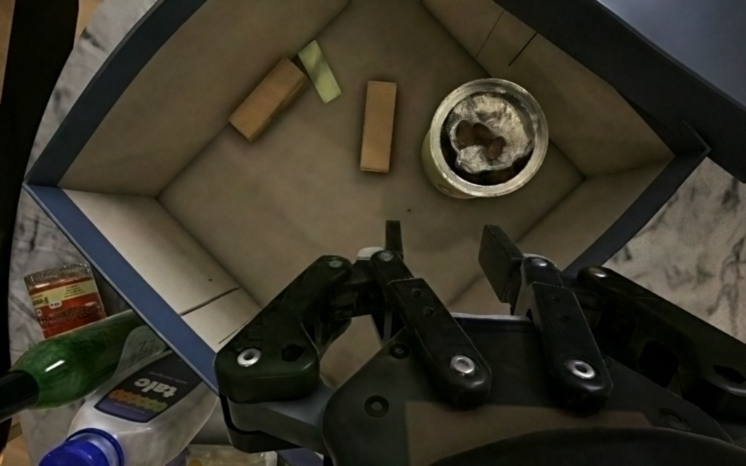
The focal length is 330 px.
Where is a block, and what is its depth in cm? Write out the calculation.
Pixel: (379, 147)
Edges: (374, 170), (382, 81)
Apparent size = sqrt((382 - 374)^2 + (170 - 81)^2) = 89 px
Actual size ≈ 7.7 cm
Distance from the camera = focal length * actual size / apparent size = 330 * 7.7 / 89 = 28.6 cm
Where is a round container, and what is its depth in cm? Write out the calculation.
Pixel: (518, 130)
Edges: (424, 138), (548, 138)
Apparent size = 548 - 424 = 124 px
Actual size ≈ 8.9 cm
Distance from the camera = focal length * actual size / apparent size = 330 * 8.9 / 124 = 23.7 cm
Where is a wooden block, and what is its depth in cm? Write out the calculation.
Pixel: (287, 79)
Edges: (240, 131), (298, 68)
Apparent size = sqrt((298 - 240)^2 + (131 - 68)^2) = 86 px
Actual size ≈ 7.5 cm
Distance from the camera = focal length * actual size / apparent size = 330 * 7.5 / 86 = 28.8 cm
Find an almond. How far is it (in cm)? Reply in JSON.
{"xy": [465, 138], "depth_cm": 25.3}
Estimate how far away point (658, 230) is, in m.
0.307
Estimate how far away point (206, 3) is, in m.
0.212
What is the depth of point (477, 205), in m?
0.306
